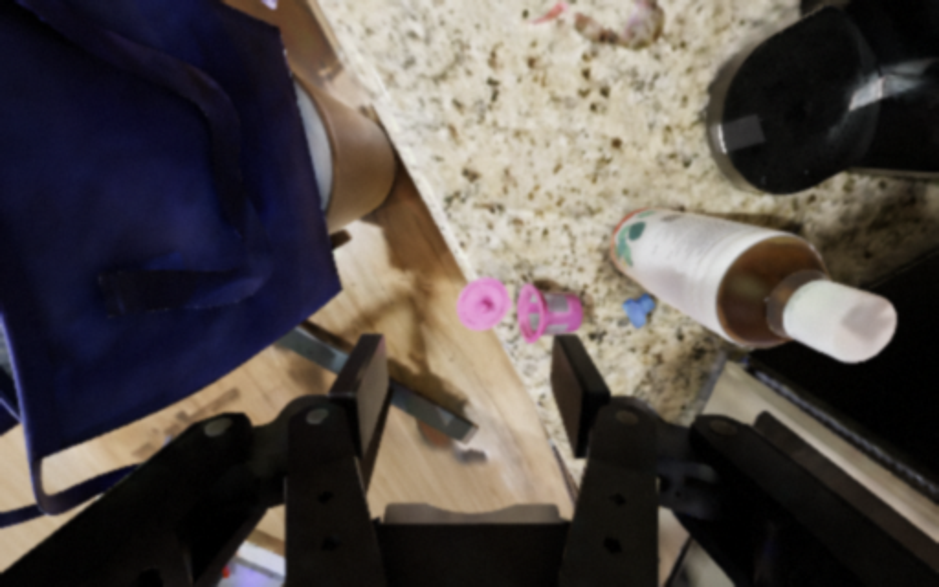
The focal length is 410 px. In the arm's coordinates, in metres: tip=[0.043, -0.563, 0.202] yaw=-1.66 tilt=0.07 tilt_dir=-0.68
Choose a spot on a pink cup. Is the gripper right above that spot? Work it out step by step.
Pink cup: at (560, 307)
Going straight down, the gripper lands at: (459, 239)
Error right in the image ~ 0.084 m
Error up in the image ~ -0.052 m
Image right, in the arm's axes = (cos(yaw), sin(yaw)) = (cos(-1.66), sin(-1.66)) = (-0.089, -0.996)
Image up, in the arm's axes = (-sin(yaw), cos(yaw)) = (0.996, -0.089)
Move = error right * image right + error up * image up = 0.084 * (-0.089, -0.996) + (-0.052) * (0.996, -0.089) = (-0.059, -0.079) m
New position = tip + move = (0.043, -0.563) + (-0.059, -0.079) = (-0.016, -0.642) m
Distance to move = sqrt((-0.059)**2 + (-0.079)**2) = 0.099 m
Lined up (within 0.02 m)? 0.099 >= 0.02, so no
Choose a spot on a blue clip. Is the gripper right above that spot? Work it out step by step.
Blue clip: at (639, 305)
Going straight down, the gripper lands at: (459, 239)
Error right in the image ~ 0.165 m
Error up in the image ~ -0.061 m
Image right, in the arm's axes = (cos(yaw), sin(yaw)) = (cos(-1.66), sin(-1.66)) = (-0.089, -0.996)
Image up, in the arm's axes = (-sin(yaw), cos(yaw)) = (0.996, -0.089)
Move = error right * image right + error up * image up = 0.165 * (-0.089, -0.996) + (-0.061) * (0.996, -0.089) = (-0.075, -0.159) m
New position = tip + move = (0.043, -0.563) + (-0.075, -0.159) = (-0.032, -0.722) m
Distance to move = sqrt((-0.075)**2 + (-0.159)**2) = 0.176 m
Lined up (within 0.02 m)? 0.176 >= 0.02, so no
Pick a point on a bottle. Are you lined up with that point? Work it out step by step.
Bottle: at (666, 248)
Going straight down, the gripper lands at: (459, 239)
Error right in the image ~ 0.137 m
Error up in the image ~ 0.009 m, ignoring height (the point only appears below the landing spot because of the viewpoint)
Image right, in the arm's axes = (cos(yaw), sin(yaw)) = (cos(-1.66), sin(-1.66)) = (-0.089, -0.996)
Image up, in the arm's axes = (-sin(yaw), cos(yaw)) = (0.996, -0.089)
Move = error right * image right + error up * image up = 0.137 * (-0.089, -0.996) + 0.009 * (0.996, -0.089) = (-0.003, -0.137) m
New position = tip + move = (0.043, -0.563) + (-0.003, -0.137) = (0.040, -0.700) m
Distance to move = sqrt((-0.003)**2 + (-0.137)**2) = 0.137 m
Lined up (within 0.02 m)? 0.137 >= 0.02, so no
